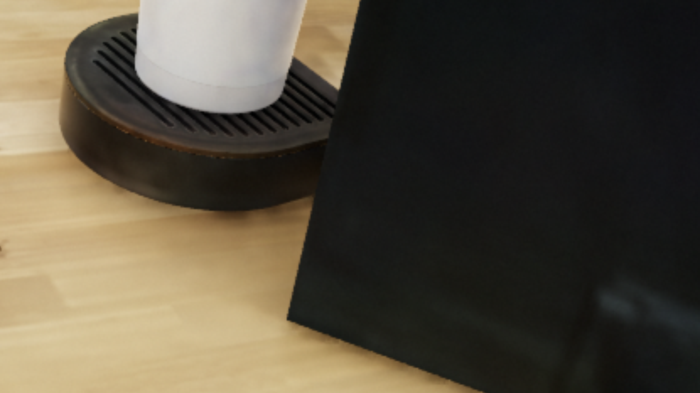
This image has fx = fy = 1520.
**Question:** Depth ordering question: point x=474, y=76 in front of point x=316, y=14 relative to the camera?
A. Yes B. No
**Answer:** A

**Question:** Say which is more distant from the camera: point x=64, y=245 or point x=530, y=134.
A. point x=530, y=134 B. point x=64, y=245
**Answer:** B

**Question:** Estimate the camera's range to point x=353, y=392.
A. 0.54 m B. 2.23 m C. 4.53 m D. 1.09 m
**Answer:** A

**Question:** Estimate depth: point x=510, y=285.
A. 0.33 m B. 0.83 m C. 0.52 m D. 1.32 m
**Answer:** C

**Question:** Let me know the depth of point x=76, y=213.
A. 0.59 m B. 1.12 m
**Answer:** A

